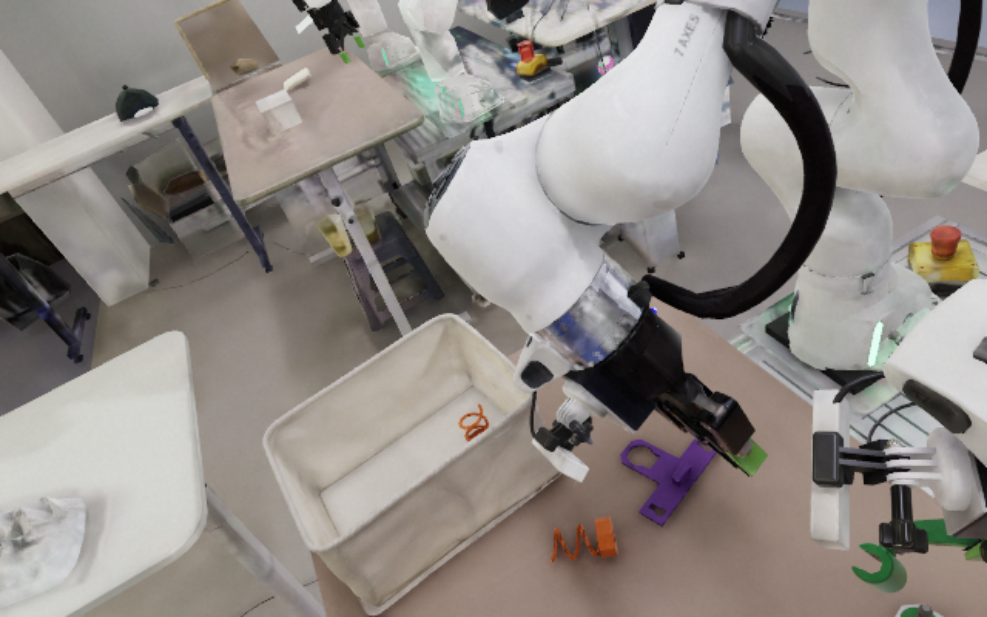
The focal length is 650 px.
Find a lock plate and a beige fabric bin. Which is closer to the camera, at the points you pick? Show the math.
Lock plate: pixel (697, 458), depth ≈ 74.6 cm
Beige fabric bin: pixel (358, 500), depth ≈ 83.5 cm
Comparison: 74.6 < 83.5
Closer to the camera: lock plate
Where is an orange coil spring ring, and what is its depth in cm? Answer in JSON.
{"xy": [603, 523], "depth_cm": 68.1}
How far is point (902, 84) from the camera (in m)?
0.664
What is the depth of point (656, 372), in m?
0.496
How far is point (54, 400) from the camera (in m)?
1.270
